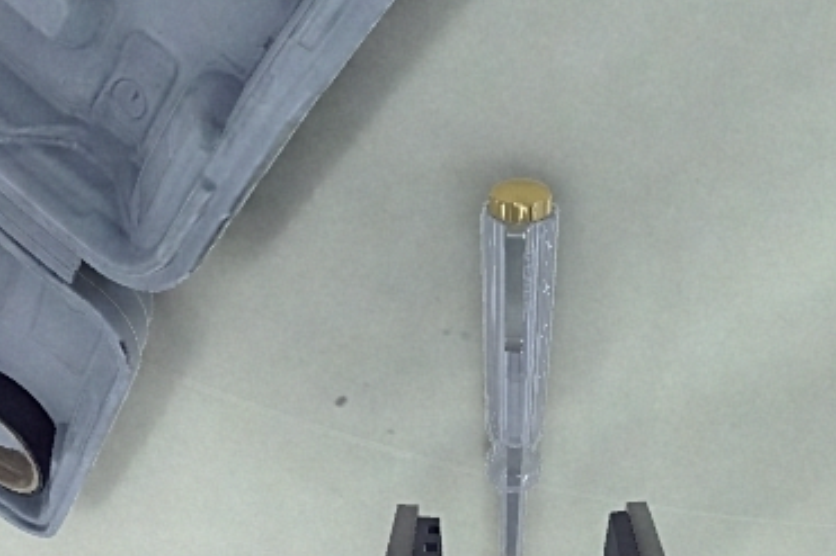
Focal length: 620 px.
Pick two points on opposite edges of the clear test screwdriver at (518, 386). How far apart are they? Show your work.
Real span ≈ 1.2 cm
Edge pixels: (484, 386), (547, 386)
Span in the image = 547 − 484 = 63 px
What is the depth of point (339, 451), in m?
0.140
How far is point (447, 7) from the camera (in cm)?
9.6
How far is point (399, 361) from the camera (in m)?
0.127
